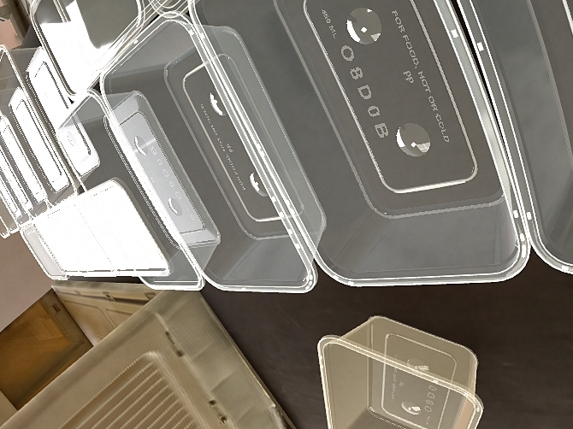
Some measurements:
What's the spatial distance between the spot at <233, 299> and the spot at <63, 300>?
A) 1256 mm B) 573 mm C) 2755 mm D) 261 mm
B
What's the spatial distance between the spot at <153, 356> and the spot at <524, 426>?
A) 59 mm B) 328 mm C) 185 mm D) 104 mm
B
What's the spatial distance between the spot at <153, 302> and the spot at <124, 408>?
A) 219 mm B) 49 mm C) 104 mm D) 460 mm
C
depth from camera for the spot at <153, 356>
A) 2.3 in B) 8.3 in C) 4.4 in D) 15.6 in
D
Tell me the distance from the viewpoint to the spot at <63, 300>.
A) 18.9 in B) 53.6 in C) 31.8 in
C
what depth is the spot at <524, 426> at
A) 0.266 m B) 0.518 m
A
